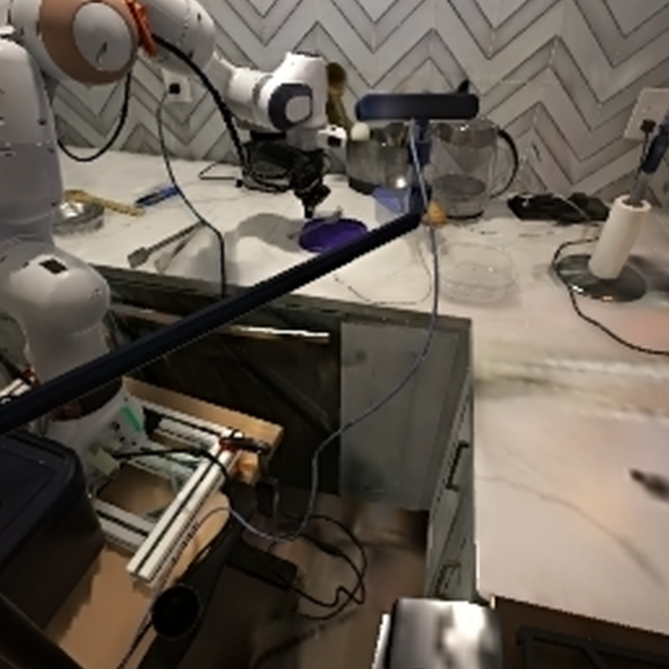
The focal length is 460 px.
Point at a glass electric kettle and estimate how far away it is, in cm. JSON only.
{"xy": [459, 167], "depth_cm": 110.6}
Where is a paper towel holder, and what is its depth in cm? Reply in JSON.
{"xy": [618, 279], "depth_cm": 98.4}
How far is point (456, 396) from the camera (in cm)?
108.5
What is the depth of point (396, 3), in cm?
112.8
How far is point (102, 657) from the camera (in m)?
0.618
